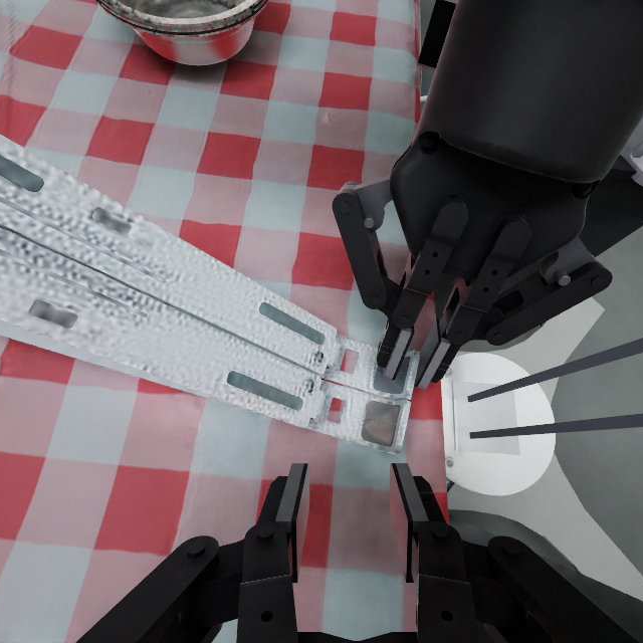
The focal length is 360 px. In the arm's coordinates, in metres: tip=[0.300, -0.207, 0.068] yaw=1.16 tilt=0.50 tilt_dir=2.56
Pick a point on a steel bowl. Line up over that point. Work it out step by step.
Steel bowl: pixel (234, 41)
Where the gripper would land: (336, 479)
Gap right in the image ≈ -0.083 m
Gap up in the image ≈ 0.318 m
Image right, in the arm's axes = (cos(yaw), sin(yaw)) = (cos(1.16), sin(1.16)) = (0.399, 0.917)
Image up, in the arm's axes = (-sin(yaw), cos(yaw)) = (-0.917, 0.399)
Move = gap right × image right + gap up × image up = -0.083 × (0.399, 0.917) + 0.318 × (-0.917, 0.399) = (-0.325, 0.051) m
New position = tip + move = (0.300, -0.207) + (-0.325, 0.051) = (-0.025, -0.156) m
Distance to move = √((-0.325)² + 0.051²) = 0.329 m
Lined up before moving (within 0.02 m)? 0.329 ≥ 0.02, so no
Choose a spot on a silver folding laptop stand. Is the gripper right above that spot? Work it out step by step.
Silver folding laptop stand: pixel (214, 341)
Where the gripper would land: (336, 479)
Gap right in the image ≈ -0.063 m
Gap up in the image ≈ 0.064 m
Image right, in the arm's axes = (cos(yaw), sin(yaw)) = (cos(1.16), sin(1.16)) = (0.399, 0.917)
Image up, in the arm's axes = (-sin(yaw), cos(yaw)) = (-0.917, 0.399)
Move = gap right × image right + gap up × image up = -0.063 × (0.399, 0.917) + 0.064 × (-0.917, 0.399) = (-0.084, -0.032) m
New position = tip + move = (0.300, -0.207) + (-0.084, -0.032) = (0.216, -0.239) m
Distance to move = √((-0.084)² + (-0.032)²) = 0.090 m
Lined up (within 0.02 m)? 0.090 ≥ 0.02, so no
